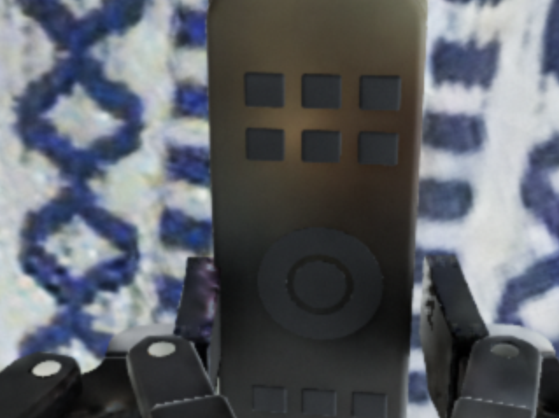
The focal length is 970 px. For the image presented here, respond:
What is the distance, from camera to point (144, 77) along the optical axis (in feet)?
0.905

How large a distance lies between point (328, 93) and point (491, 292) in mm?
123

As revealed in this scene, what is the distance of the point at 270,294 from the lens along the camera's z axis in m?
0.202

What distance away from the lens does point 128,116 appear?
0.281m

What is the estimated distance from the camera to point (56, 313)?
0.306 metres

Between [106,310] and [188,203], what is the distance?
1.84 inches

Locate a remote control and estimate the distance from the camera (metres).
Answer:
(335, 100), 0.184 metres

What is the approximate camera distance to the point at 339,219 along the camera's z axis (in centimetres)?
19.4

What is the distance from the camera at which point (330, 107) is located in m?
0.185

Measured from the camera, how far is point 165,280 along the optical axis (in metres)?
0.299

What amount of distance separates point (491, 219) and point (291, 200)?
10.2 centimetres

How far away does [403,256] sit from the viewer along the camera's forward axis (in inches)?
7.68

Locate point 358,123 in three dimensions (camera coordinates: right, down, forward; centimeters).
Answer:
(1.5, -1.6, 18.6)

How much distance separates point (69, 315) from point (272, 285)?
12.5 centimetres

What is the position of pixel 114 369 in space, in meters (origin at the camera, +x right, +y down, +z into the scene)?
(-0.029, 0.028, 0.169)
